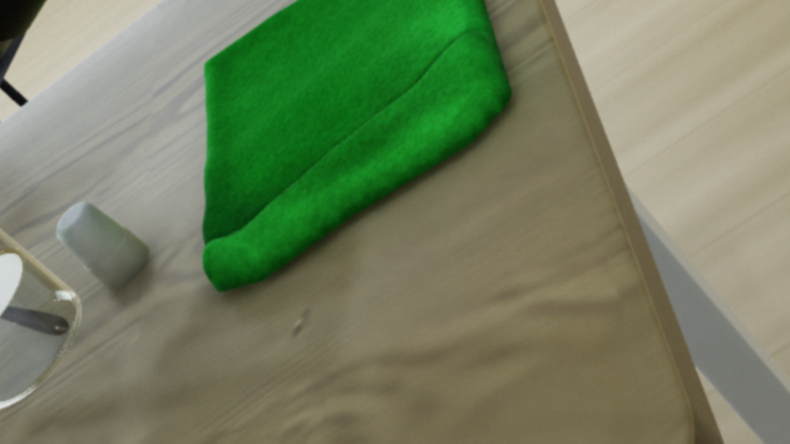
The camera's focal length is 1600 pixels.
### Any idea how wide the tapered cap at 88,230 is? Use millimeters. Return JSON.
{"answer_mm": 26}

### length the tapered cap at 88,230 please
Use millimeters. Return JSON.
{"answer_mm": 46}

